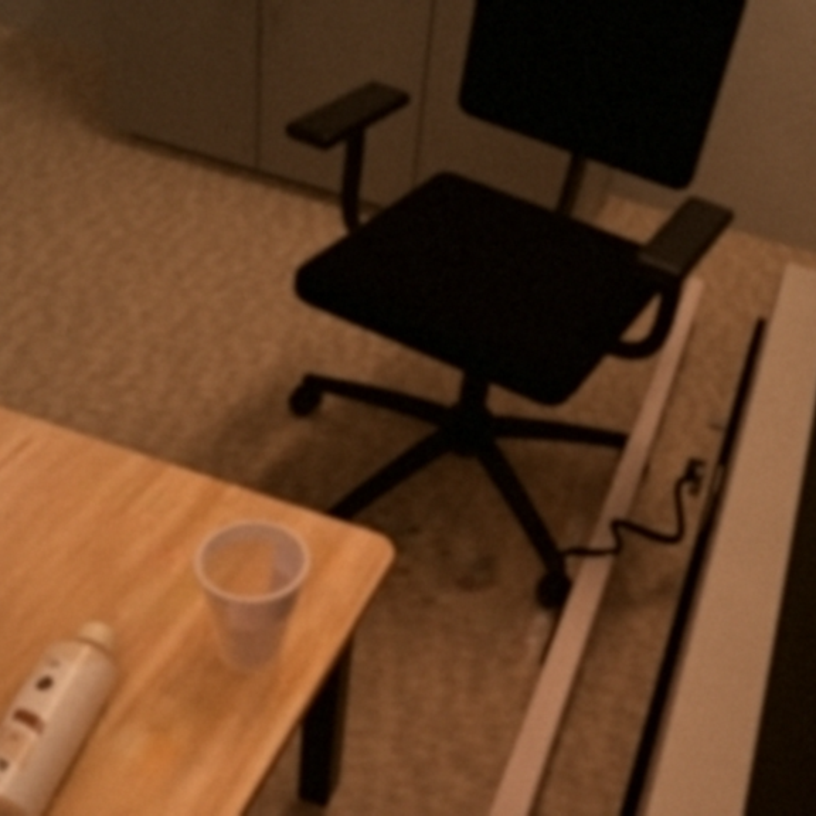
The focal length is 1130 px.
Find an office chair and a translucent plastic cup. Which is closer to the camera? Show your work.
Office chair: pixel (575, 281), depth ≈ 176.8 cm
Translucent plastic cup: pixel (251, 568), depth ≈ 111.6 cm
Depths: 111.6 < 176.8
Answer: translucent plastic cup
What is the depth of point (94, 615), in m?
1.13
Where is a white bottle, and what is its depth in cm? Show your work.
Pixel: (68, 694)
Opposite edges: (2, 715), (70, 759)
Span in pixels = √((70 − 2)² + (759 − 715)²) = 81 px
Physical span ≈ 6.8 cm
Depth = focal length × physical span ÷ span in pixels = 1130 × 6.8 ÷ 81 = 94.9 cm
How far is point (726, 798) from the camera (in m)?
1.36
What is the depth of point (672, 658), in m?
1.72
